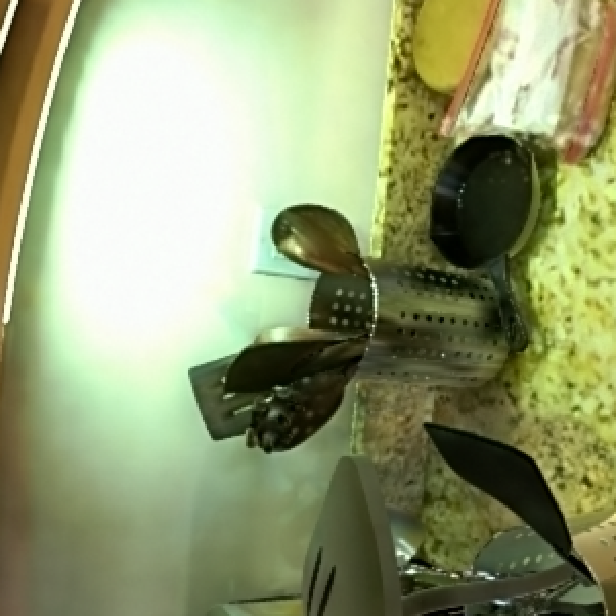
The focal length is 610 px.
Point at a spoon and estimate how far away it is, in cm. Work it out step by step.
Position in the image: (308, 230)
Endpoints: (272, 226), (359, 248)
Apparent size = sqrt((359 - 272)^2 + (248 - 226)^2) = 90 px
Physical size ≈ 8.4 cm
Distance from the camera = focal length * physical size / apparent size = 610 * 8.4 / 90 = 56.9 cm
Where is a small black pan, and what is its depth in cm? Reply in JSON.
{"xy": [496, 195], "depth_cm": 67.2}
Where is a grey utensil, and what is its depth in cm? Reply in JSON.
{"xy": [336, 604], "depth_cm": 10.4}
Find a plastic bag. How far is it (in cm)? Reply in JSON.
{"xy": [526, 78], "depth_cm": 54.5}
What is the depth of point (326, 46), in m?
0.683
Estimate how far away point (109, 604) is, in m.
0.500
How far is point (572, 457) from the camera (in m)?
0.528
